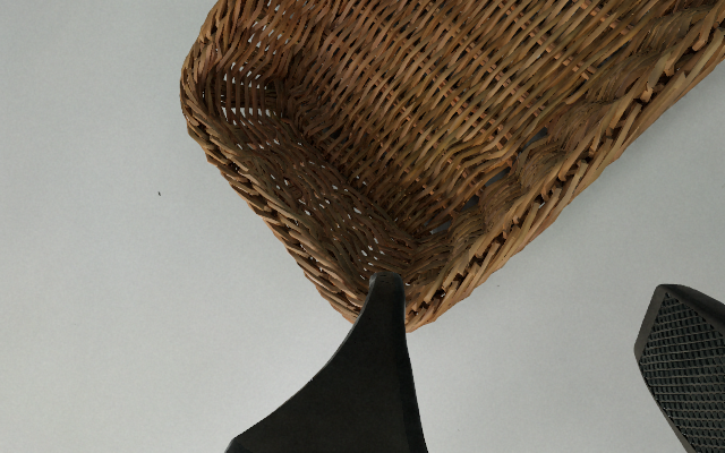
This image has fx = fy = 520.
more remote of the spot at pixel x=363, y=264 and the brown wicker basket near x=673, y=31:
spot at pixel x=363, y=264
more distant of the spot at pixel x=222, y=232 / the spot at pixel x=41, y=251:
spot at pixel x=41, y=251
the spot at pixel x=640, y=300 vs the spot at pixel x=147, y=88 farther:
spot at pixel x=147, y=88
closer to viewer the spot at pixel x=303, y=220 vs the spot at pixel x=668, y=287:
spot at pixel x=668, y=287
the brown wicker basket near x=673, y=31 to the spot at pixel x=222, y=232 dist (inches):
11.8
